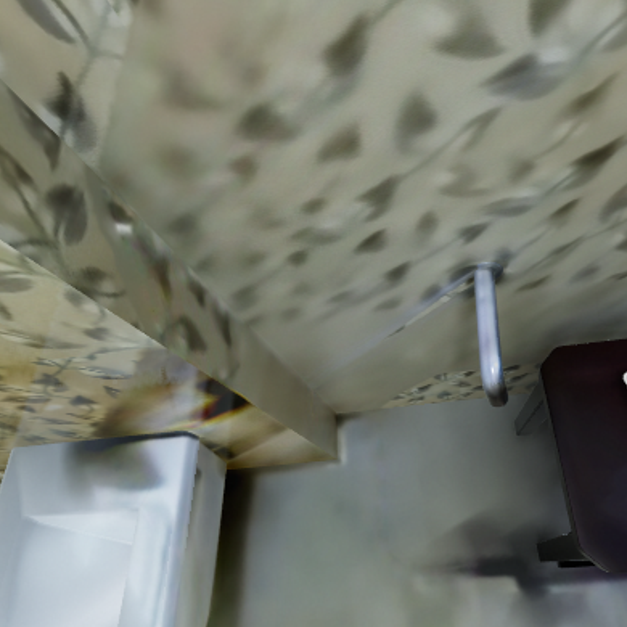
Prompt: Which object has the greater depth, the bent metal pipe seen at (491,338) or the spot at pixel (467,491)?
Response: The spot at pixel (467,491)

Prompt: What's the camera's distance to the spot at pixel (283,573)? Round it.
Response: 104 centimeters

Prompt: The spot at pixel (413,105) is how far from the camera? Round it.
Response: 37 centimeters

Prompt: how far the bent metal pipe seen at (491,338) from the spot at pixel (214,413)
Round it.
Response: 47 centimeters

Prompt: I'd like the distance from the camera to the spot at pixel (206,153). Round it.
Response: 44 centimeters

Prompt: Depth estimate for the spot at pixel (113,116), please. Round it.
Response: 42 centimeters

